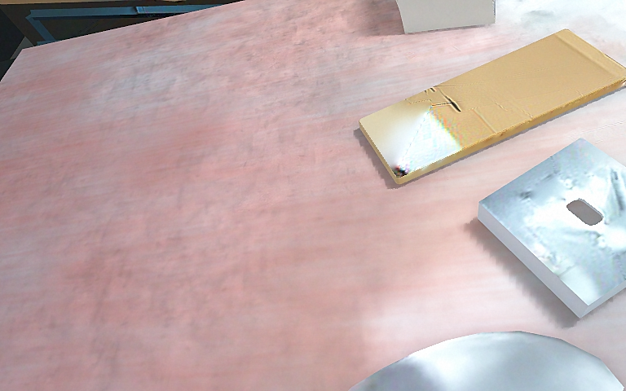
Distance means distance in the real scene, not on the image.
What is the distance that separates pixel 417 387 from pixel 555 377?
0.343 ft

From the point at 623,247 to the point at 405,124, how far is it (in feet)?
0.86

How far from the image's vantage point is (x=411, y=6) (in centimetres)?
63.4

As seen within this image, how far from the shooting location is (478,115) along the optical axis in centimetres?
52.2

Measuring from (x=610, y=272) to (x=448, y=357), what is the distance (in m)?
0.15

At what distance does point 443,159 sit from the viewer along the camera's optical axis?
19.74 inches

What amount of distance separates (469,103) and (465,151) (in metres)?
0.07

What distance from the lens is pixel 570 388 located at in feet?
1.08

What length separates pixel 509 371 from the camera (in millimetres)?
344

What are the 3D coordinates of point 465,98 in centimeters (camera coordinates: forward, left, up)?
(54.3, -19.0, 12.2)

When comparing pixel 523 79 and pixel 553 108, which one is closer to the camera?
pixel 553 108

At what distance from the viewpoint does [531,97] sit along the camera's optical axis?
51.7 cm

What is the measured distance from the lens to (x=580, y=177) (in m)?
0.42

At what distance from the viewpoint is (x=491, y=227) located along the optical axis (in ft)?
1.46

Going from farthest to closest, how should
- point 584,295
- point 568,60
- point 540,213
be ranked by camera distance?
point 568,60
point 540,213
point 584,295

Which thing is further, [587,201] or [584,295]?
[587,201]

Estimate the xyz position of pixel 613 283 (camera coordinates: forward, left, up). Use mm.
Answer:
(363, -251, -73)
